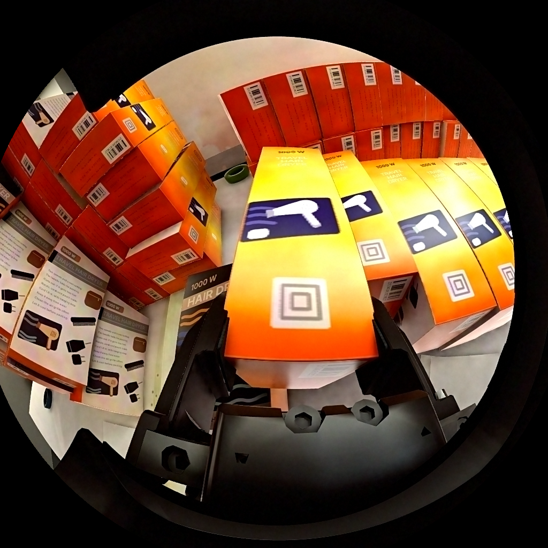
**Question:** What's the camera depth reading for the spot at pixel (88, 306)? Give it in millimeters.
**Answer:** 201 mm

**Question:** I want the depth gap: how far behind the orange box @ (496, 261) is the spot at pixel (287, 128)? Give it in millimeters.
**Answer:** 144 mm

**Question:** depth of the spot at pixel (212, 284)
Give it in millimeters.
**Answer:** 235 mm

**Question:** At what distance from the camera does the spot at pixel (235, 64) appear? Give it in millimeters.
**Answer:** 289 mm

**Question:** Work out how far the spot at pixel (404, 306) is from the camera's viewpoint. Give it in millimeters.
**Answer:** 139 mm

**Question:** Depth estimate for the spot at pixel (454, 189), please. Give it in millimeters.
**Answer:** 128 mm

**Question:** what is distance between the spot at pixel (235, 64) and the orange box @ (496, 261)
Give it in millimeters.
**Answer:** 581 mm

